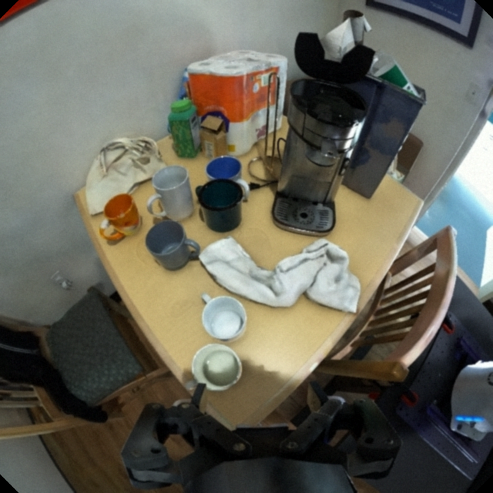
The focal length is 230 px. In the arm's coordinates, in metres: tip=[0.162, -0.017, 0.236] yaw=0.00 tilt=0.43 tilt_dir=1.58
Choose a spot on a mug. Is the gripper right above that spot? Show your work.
Mug: pixel (233, 314)
Where the gripper would land: (251, 380)
Error right in the picture ≈ -0.038 m
Error up in the picture ≈ 0.134 m
Picture right, in the arm's axes = (cos(yaw), sin(yaw)) = (cos(0.00), sin(0.00)) = (1.000, 0.000)
Picture up, in the arm's axes = (-sin(yaw), cos(yaw)) = (0.000, 1.000)
Move = error right × picture right + error up × picture up = -0.038 × (1.000, 0.000) + 0.134 × (0.000, 1.000) = (-0.038, 0.134) m
Target = tip + move = (0.162, -0.017) + (-0.038, 0.134) = (0.124, 0.117) m
Length of the move = √((-0.038)² + 0.134²) = 0.139 m
Lined up (within 0.02 m)? 0.139 ≥ 0.02, so no
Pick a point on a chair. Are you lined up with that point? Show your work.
Chair: pixel (439, 301)
Where the gripper would land: (251, 380)
Error right in the picture ≈ 0.405 m
Error up in the picture ≈ 0.102 m
Picture right, in the arm's axes = (cos(yaw), sin(yaw)) = (cos(0.00), sin(0.00)) = (1.000, 0.000)
Picture up, in the arm's axes = (-sin(yaw), cos(yaw)) = (0.000, 1.000)
Move = error right × picture right + error up × picture up = 0.405 × (1.000, 0.000) + 0.102 × (0.000, 1.000) = (0.405, 0.102) m
Target = tip + move = (0.162, -0.017) + (0.405, 0.102) = (0.567, 0.085) m
Length of the move = √(0.405² + 0.102²) = 0.418 m
Lined up (within 0.02 m)? 0.418 ≥ 0.02, so no
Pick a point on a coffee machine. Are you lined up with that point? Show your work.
Coffee machine: pixel (345, 120)
Where the gripper would land: (251, 380)
Error right in the picture ≈ 0.148 m
Error up in the picture ≈ 0.342 m
Picture right, in the arm's axes = (cos(yaw), sin(yaw)) = (cos(0.00), sin(0.00)) = (1.000, 0.000)
Picture up, in the arm's axes = (-sin(yaw), cos(yaw)) = (0.000, 1.000)
Move = error right × picture right + error up × picture up = 0.148 × (1.000, 0.000) + 0.342 × (0.000, 1.000) = (0.148, 0.342) m
Target = tip + move = (0.162, -0.017) + (0.148, 0.342) = (0.310, 0.325) m
Length of the move = √(0.148² + 0.342²) = 0.373 m
Lined up (within 0.02 m)? 0.373 ≥ 0.02, so no
